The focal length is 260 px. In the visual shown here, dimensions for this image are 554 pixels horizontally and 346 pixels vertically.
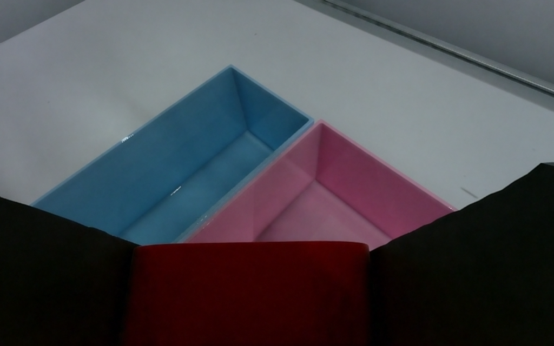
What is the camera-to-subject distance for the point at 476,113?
9.13 inches

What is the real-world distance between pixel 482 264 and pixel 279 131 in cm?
16.2

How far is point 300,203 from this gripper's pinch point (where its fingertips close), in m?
0.121

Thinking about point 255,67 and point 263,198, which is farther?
point 255,67

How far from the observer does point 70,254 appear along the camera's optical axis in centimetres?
4.7

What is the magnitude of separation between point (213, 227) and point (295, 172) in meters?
0.063

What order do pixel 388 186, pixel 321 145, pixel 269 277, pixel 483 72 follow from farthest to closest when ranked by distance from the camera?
pixel 483 72 → pixel 321 145 → pixel 388 186 → pixel 269 277

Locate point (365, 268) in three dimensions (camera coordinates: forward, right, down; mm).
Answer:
(62, 21, 23)

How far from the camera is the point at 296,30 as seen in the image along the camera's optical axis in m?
0.308

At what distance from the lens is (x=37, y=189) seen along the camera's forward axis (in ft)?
0.742

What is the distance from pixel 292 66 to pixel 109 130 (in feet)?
0.632

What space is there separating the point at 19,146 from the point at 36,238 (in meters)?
0.299

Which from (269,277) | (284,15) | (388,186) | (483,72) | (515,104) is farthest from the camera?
(284,15)

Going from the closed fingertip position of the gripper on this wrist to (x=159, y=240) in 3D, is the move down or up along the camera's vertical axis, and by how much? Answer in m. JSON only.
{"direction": "down", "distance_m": 0.026}

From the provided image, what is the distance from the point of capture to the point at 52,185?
227 mm

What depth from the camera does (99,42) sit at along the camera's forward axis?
0.324 metres

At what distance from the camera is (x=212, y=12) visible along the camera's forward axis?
0.340 metres

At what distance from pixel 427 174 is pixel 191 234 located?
7.10 inches

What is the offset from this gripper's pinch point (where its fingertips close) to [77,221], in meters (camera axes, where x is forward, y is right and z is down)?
(0.081, -0.115, 0.006)

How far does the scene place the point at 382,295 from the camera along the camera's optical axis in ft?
0.200

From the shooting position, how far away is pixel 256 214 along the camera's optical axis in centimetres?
16.0

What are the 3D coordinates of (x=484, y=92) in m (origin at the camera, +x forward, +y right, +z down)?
(0.243, 0.191, -0.074)

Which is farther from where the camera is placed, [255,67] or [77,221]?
[255,67]

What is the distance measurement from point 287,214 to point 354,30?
0.234m

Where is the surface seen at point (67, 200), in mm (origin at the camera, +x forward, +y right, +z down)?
(147, -117, 15)

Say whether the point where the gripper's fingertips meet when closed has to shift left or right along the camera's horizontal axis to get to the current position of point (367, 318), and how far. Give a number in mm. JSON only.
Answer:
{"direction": "right", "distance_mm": 26}

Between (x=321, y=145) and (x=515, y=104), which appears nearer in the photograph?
(x=321, y=145)
